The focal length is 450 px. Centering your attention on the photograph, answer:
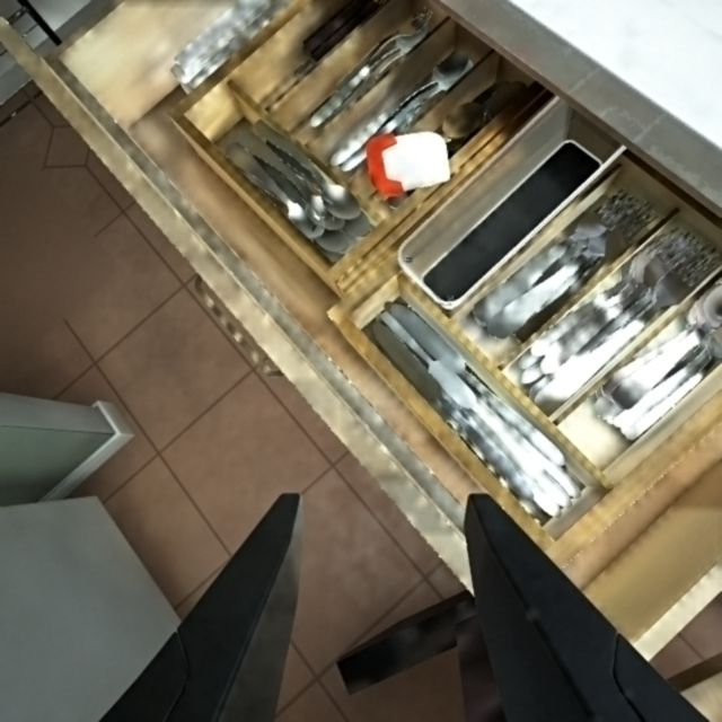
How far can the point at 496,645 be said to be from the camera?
0.078 metres

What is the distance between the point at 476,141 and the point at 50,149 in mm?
1665

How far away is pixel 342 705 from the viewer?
1050mm

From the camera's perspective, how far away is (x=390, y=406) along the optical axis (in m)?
0.468

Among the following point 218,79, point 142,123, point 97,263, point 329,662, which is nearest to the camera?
point 218,79

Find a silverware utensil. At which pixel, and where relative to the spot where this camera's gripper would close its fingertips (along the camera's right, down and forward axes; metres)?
[511, 322], offset (0.142, -0.070, 0.344)

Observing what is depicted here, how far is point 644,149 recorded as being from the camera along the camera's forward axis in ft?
1.009

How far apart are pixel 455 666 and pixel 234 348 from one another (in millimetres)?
964

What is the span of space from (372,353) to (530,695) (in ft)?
1.165

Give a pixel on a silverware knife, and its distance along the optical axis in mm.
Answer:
(416, 372), 440 mm

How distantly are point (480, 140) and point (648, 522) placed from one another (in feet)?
1.295

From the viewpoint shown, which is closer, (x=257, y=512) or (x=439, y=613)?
(x=439, y=613)

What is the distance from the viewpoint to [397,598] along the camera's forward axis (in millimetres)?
1081

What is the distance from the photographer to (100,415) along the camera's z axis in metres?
1.234

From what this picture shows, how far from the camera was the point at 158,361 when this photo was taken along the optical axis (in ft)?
4.275

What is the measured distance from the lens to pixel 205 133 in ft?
1.788

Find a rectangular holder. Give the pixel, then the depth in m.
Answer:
[519,181], 0.448 m

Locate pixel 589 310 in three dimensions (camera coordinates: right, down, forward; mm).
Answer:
(214, -47, 423)

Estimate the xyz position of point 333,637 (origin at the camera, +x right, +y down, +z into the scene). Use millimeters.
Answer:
(-66, 664, 1083)
